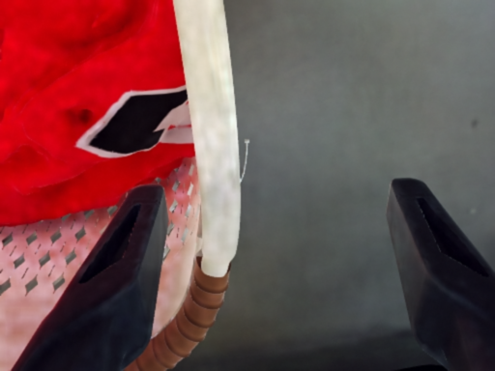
Q1. Check whether the end effector's approach axis comes within 0.04 m of the point at (171,123). Reply YES or NO.
A1. NO

Q2. which one closer to gripper, the point at (168,127) or the point at (354,188)?
A2. the point at (168,127)

Q3. How far is it, along the gripper's heading, from the fingertips to the point at (171,123)?
A3. 0.093 m

